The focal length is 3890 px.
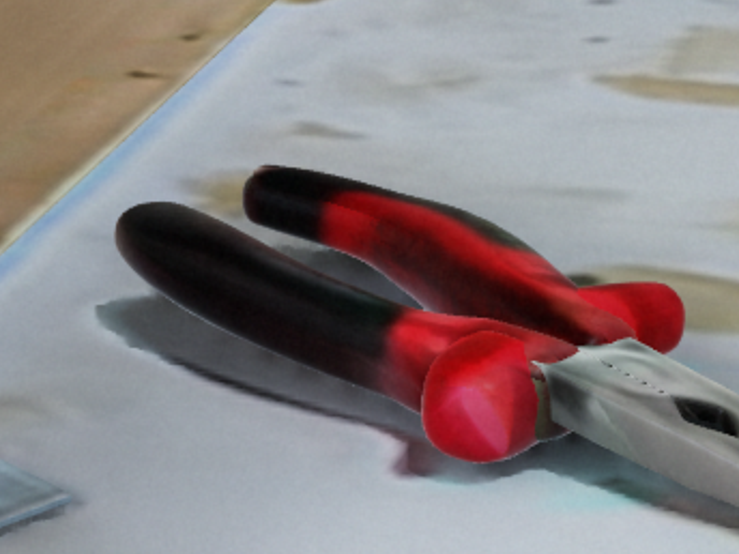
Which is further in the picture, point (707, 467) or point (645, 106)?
point (645, 106)

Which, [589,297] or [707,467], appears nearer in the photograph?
[707,467]

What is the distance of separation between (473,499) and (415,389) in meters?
0.027

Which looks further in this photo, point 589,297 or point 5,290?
point 5,290

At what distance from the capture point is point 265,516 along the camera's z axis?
65.2 centimetres

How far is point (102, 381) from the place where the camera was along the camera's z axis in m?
0.705

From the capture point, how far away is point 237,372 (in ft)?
2.325

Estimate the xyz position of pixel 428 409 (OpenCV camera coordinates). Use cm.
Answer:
(1.0, 2.3, 66.2)

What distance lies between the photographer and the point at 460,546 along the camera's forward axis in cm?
64.1

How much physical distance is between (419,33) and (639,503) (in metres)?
0.253

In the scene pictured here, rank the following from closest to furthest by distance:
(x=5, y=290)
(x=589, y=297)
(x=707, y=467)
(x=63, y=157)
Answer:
(x=707, y=467)
(x=589, y=297)
(x=5, y=290)
(x=63, y=157)

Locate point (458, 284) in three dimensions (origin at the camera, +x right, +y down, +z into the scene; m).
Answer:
(0.016, 0.001, 0.702)

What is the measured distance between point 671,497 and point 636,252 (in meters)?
0.112

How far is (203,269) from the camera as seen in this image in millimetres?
703

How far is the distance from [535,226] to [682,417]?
12.8 cm

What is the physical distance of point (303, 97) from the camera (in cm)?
84.8

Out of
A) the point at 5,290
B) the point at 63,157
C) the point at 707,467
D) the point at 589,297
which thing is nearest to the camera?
the point at 707,467

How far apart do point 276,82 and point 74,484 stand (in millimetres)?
210

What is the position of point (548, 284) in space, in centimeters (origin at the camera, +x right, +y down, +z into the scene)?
(3.2, 0.1, 69.0)

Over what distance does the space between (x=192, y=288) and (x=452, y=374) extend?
0.066 m

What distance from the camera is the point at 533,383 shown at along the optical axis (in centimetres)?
66.3

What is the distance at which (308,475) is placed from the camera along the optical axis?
667 mm

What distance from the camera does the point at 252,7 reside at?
0.908 metres
